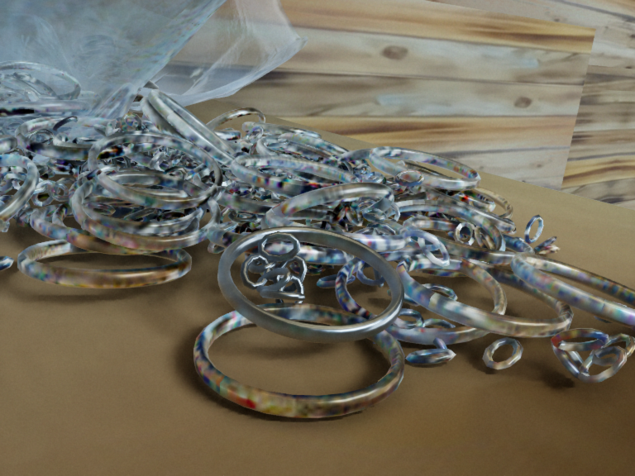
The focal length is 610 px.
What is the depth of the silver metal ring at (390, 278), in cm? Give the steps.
Physical size: about 2.4 cm
Edges: (218, 269), (403, 300)
Size in the image = sqrt((403 - 218)^2 + (300 - 269)^2) = 188 px
Distance from the camera = focal length * physical size / size in the image = 610 * 2.4 / 188 = 7.8 cm
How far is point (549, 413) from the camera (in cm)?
6.7
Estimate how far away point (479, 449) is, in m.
0.060
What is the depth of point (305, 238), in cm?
9.1
